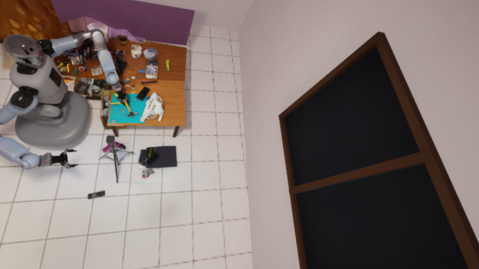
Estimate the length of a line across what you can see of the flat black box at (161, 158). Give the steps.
Actual size ≈ 22.5 cm
Edges: (161, 146), (161, 167)
Apparent size = 167 − 146 = 21 px
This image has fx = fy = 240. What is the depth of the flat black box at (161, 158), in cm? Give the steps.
Depth = focal length × actual size ÷ apparent size = 240 × 22.5 ÷ 21 = 257.1 cm
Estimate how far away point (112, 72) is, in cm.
196.1
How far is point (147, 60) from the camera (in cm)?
249.9
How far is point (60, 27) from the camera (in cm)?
260.7
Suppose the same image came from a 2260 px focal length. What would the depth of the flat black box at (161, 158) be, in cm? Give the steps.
Depth = focal length × actual size ÷ apparent size = 2260 × 22.5 ÷ 21 = 2421.4 cm
